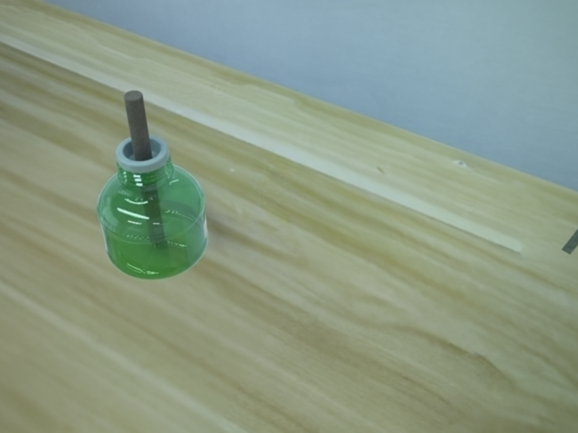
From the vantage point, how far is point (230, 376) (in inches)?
10.14

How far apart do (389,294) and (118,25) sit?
0.32m

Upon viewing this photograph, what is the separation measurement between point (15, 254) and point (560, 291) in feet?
0.81

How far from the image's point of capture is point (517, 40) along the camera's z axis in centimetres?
34.8

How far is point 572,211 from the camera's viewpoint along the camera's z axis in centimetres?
33.1

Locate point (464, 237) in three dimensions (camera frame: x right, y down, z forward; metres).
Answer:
(0.083, 0.010, 0.316)

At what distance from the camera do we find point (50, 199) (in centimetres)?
32.9

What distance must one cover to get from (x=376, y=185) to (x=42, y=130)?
18.9 cm

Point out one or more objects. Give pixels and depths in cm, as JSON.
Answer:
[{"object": "green liquid bottle", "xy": [146, 245], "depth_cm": 27.5}]

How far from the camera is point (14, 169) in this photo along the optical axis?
1.134ft

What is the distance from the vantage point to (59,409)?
0.25 metres

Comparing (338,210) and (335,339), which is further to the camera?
(338,210)

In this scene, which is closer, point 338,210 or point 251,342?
point 251,342

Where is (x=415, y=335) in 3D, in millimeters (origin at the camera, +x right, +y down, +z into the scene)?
(52, 49, 274)

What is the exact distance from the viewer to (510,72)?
0.36 m

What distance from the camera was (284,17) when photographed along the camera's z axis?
1.359ft

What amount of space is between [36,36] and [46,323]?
25.0 cm

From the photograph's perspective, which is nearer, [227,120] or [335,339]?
[335,339]
